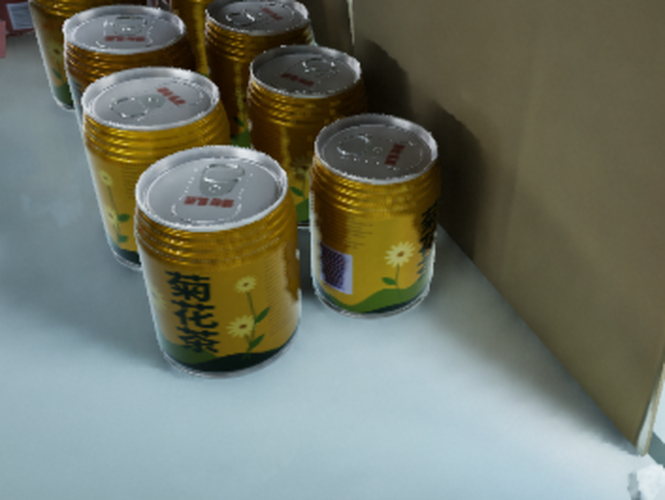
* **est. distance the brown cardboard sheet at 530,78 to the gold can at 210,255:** 16 cm
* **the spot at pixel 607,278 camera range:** 30 cm
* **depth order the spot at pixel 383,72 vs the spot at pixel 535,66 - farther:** the spot at pixel 383,72
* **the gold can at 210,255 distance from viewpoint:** 32 cm
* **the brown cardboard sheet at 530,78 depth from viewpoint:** 31 cm
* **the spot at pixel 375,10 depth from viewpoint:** 45 cm
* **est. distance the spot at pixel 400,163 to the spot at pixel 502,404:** 13 cm
